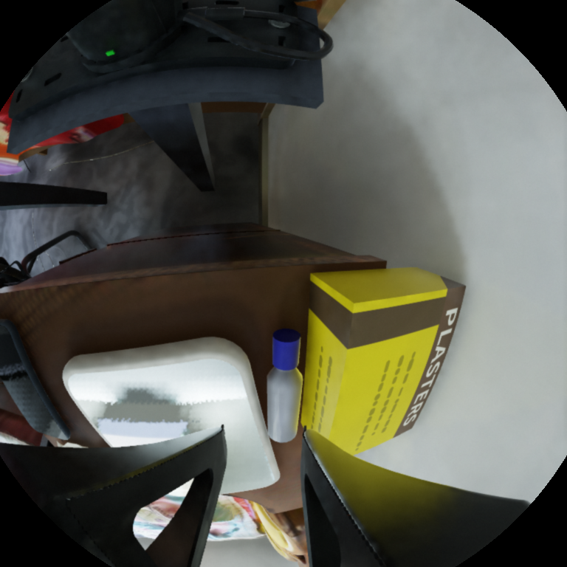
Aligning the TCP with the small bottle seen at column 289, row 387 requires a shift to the right.
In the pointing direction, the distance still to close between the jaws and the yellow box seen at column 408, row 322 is 4.2 centimeters.
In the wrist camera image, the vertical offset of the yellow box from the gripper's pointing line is 4.1 centimeters up.
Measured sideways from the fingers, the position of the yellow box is 7.8 centimeters right.
